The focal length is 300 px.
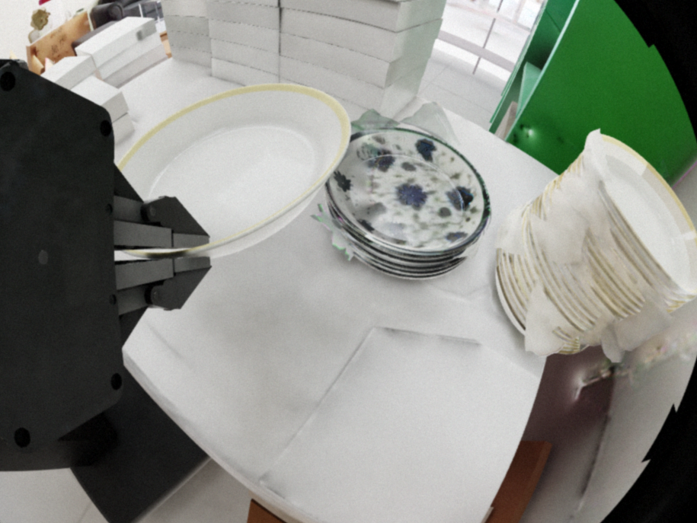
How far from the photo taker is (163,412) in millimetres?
651

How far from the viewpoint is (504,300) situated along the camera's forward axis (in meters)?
0.297

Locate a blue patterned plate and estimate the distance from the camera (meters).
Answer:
[378,165], 0.346 meters

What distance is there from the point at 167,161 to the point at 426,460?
0.367m

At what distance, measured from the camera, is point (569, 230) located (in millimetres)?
208

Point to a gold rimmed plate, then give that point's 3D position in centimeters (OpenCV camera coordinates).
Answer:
(670,240), at (36.5, -1.9, 19.7)

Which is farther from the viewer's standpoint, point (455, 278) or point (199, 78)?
point (199, 78)

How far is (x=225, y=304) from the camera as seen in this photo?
0.293 meters

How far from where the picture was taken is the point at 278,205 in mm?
181

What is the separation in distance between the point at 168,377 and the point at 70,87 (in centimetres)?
71.4

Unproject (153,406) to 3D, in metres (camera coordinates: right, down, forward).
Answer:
(-0.546, 0.415, 0.653)

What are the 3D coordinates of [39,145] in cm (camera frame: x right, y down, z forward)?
(-6.4, -2.4, 3.5)

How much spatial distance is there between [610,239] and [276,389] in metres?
0.315

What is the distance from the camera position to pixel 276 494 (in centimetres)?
21.2

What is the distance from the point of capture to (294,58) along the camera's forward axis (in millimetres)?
397

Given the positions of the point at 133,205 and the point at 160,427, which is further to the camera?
the point at 160,427

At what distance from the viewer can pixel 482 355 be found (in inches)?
11.75

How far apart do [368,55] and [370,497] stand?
20.09 inches

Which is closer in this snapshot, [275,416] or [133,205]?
[133,205]
